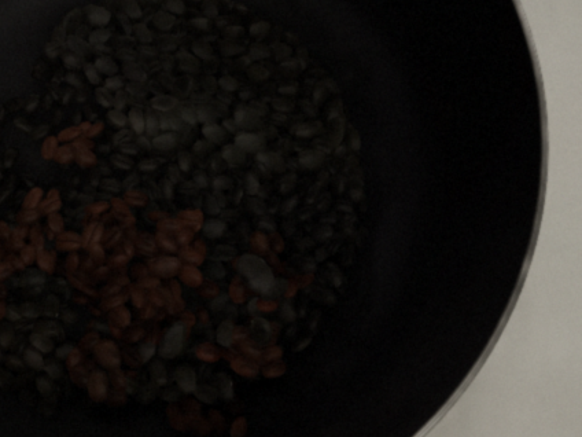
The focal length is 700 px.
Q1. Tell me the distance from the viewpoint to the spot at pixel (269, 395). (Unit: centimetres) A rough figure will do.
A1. Its depth is about 29 centimeters.

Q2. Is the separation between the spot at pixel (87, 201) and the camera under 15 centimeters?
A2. No.

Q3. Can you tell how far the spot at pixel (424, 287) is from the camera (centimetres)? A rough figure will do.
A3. 28 centimeters from the camera.

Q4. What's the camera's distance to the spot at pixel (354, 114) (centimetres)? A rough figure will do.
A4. About 32 centimeters from the camera.

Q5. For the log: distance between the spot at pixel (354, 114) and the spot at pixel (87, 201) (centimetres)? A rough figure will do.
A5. Roughly 12 centimeters.

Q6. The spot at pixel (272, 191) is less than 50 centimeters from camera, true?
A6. Yes.

